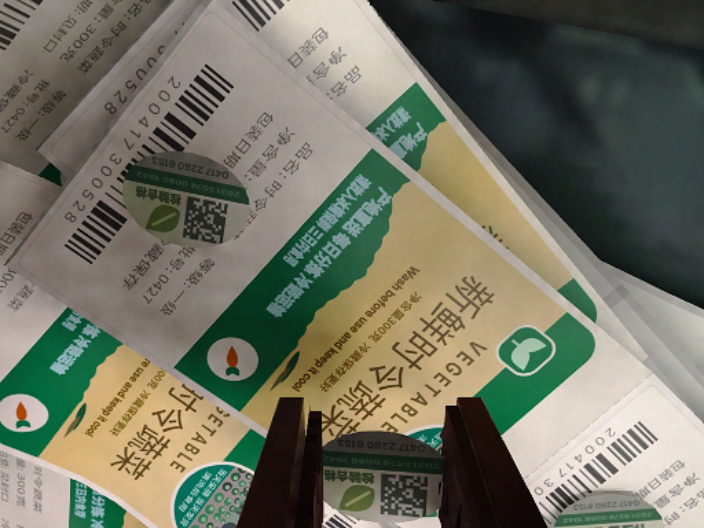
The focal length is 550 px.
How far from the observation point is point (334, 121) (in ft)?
0.324

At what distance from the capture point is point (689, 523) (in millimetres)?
122

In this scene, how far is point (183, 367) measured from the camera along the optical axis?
0.114 metres

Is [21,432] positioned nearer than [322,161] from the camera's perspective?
No

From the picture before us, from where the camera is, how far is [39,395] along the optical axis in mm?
132

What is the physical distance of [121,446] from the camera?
140mm

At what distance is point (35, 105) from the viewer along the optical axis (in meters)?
0.119

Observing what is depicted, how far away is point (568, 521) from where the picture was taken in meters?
0.123

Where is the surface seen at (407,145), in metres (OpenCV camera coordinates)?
(0.011, -0.024, 0.110)

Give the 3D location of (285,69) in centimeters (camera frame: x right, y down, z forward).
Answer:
(-1.2, -3.4, 9.6)

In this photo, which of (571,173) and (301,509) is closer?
(301,509)

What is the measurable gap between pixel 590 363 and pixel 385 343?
43 mm

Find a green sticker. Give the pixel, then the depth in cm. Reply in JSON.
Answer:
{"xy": [398, 472], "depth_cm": 8.8}

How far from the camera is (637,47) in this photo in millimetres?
117

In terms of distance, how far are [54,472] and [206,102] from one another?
10.9 cm

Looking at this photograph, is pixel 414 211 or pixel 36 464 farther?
pixel 36 464

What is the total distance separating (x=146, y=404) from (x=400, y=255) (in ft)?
0.257

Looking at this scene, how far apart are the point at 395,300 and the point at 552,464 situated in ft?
0.174
